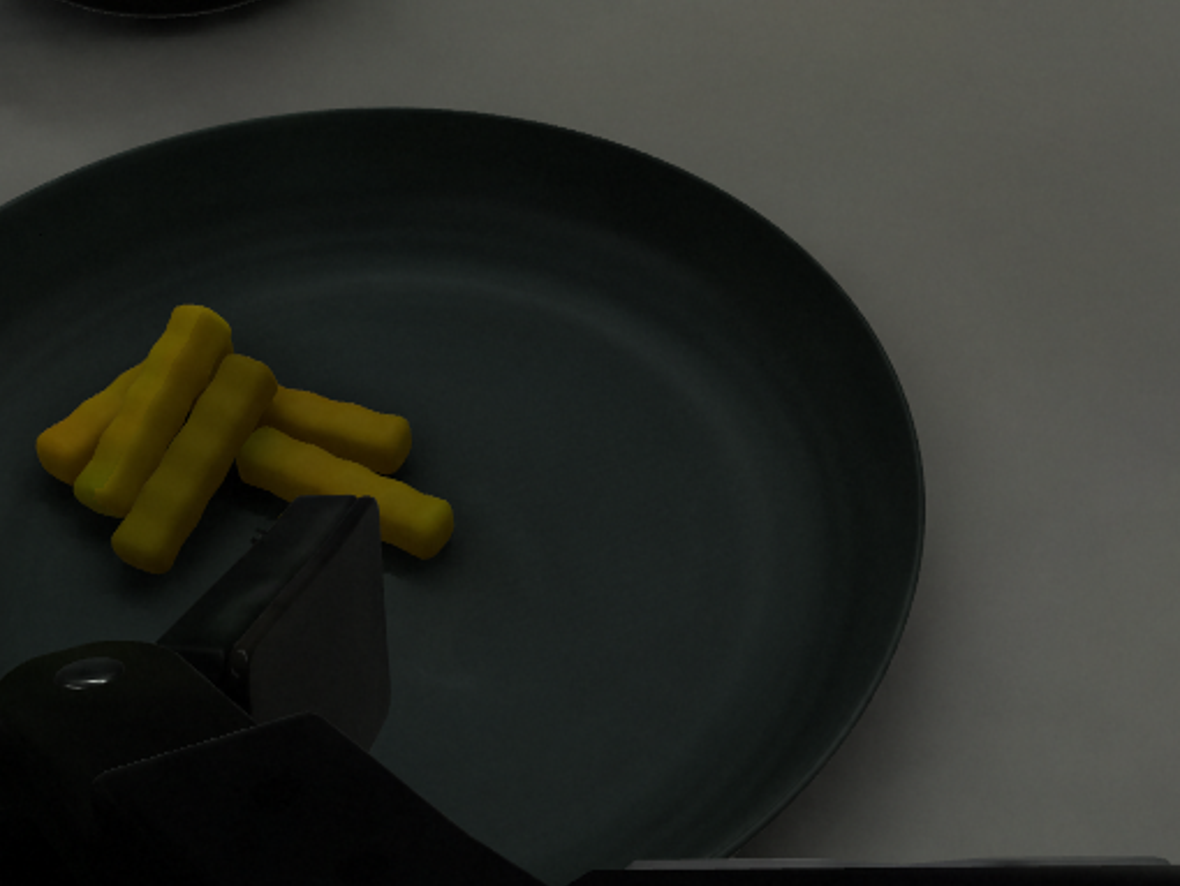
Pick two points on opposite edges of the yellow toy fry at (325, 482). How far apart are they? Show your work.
Real size ≈ 5.4 cm
Opposite edges: (240, 446), (449, 536)
Size in pixels = sqrt((449 - 240)^2 + (536 - 446)^2) = 228 px
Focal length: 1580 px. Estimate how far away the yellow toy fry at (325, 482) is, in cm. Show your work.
Depth = focal length * real size / size in pixels = 1580 * 5.4 / 228 = 37.4 cm
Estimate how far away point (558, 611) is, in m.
0.362
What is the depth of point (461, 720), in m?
0.340
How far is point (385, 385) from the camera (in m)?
0.405
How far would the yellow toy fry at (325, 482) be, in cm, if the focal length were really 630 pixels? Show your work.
Depth = focal length * real size / size in pixels = 630 * 5.4 / 228 = 14.9 cm
